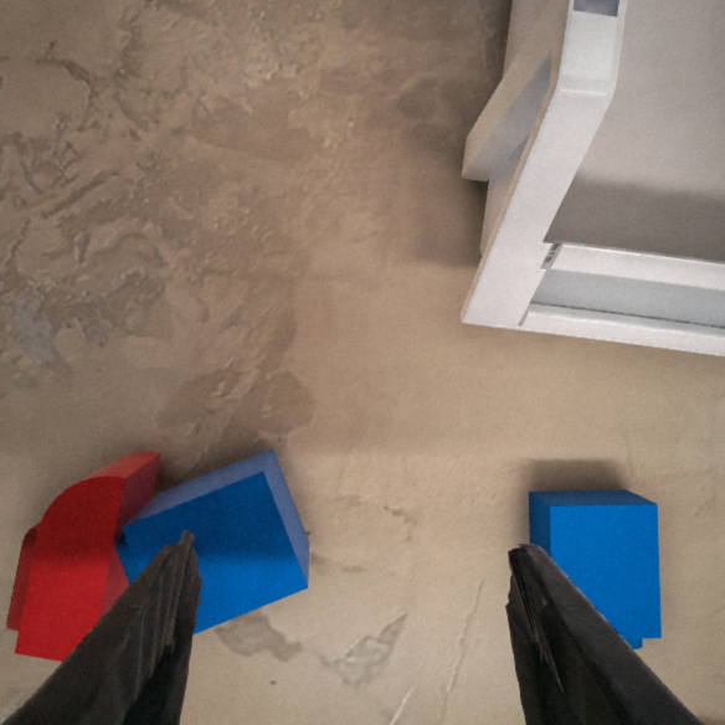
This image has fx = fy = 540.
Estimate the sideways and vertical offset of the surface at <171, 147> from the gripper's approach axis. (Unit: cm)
The in-plane displacement from the gripper axis to the surface at <171, 147> amounts to 5.6cm to the left and 5.5cm up.
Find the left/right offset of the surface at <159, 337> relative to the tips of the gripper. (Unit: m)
Roughly 0.058m to the left for the surface at <159, 337>.
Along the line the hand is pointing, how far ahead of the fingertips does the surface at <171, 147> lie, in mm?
Approx. 115mm.
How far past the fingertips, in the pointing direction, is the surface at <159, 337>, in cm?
Around 8.3cm forward.
